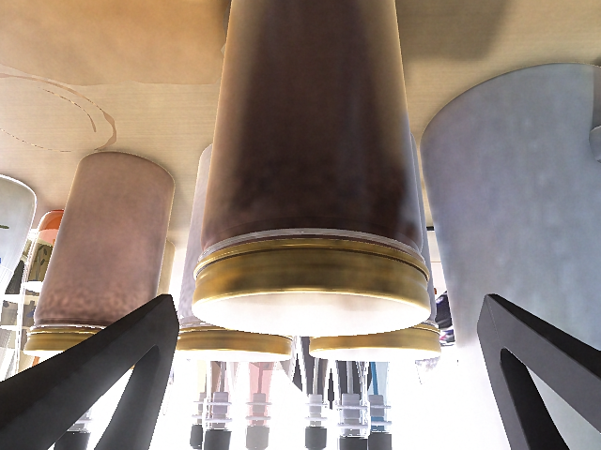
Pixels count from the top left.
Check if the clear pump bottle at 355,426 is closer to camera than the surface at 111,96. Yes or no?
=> no
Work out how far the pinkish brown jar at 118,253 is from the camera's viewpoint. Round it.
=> about 31 cm
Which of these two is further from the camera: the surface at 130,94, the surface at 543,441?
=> the surface at 130,94
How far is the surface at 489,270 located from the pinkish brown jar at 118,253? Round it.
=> about 27 cm
